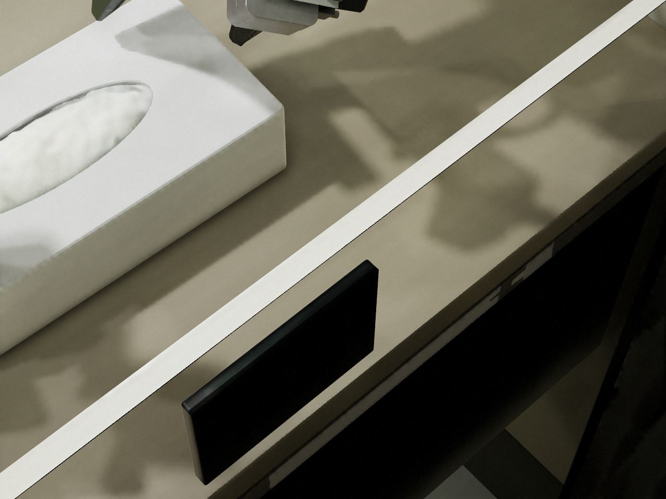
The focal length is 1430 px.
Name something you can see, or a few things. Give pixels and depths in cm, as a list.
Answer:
- black wall socket (338, 300): 71.3 cm

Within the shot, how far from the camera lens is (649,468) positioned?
1359 millimetres

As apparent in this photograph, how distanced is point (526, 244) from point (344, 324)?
17.1cm

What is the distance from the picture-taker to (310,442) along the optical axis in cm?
79.9

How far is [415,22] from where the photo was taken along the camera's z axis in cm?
95.5

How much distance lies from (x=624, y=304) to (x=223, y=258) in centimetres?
40.3

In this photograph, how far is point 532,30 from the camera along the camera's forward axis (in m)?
0.952

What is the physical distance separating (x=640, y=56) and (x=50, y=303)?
415 mm

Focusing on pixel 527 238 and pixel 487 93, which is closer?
pixel 527 238

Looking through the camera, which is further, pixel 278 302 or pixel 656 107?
pixel 656 107

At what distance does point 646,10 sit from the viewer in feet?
2.367

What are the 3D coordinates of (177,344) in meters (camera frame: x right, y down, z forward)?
(-0.068, 0.041, 0.621)

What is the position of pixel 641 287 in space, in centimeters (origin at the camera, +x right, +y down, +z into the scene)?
(23.7, 2.9, 110.1)

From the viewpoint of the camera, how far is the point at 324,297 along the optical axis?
2.342 feet

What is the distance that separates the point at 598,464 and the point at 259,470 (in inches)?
28.80

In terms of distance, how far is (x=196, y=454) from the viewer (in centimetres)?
72.3

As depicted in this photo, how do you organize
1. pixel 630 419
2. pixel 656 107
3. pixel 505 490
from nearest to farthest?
pixel 656 107 → pixel 630 419 → pixel 505 490

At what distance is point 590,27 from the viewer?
95.3 centimetres
